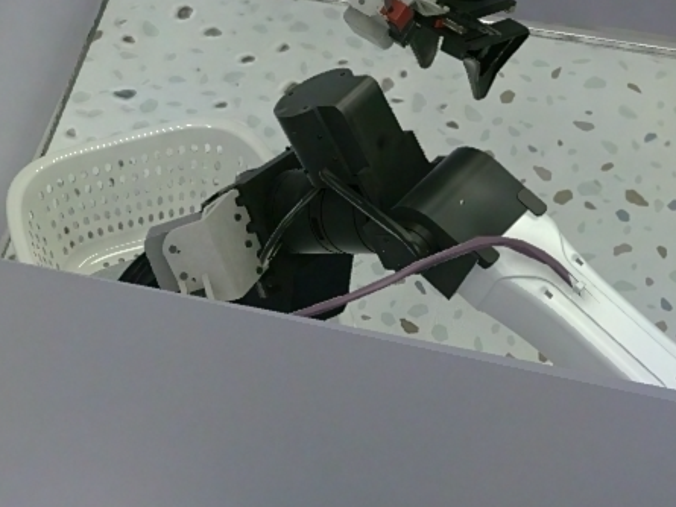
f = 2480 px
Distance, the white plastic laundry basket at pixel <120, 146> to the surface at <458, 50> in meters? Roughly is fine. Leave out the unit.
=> 0.3
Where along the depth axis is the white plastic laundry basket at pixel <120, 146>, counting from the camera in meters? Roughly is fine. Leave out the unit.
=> 2.2
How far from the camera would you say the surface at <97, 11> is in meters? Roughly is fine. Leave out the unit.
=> 2.5
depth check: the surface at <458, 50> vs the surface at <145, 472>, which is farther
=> surface at <458, 50>
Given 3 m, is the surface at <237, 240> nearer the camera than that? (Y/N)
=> Y
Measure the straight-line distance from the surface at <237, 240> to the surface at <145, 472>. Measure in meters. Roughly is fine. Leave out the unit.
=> 0.6
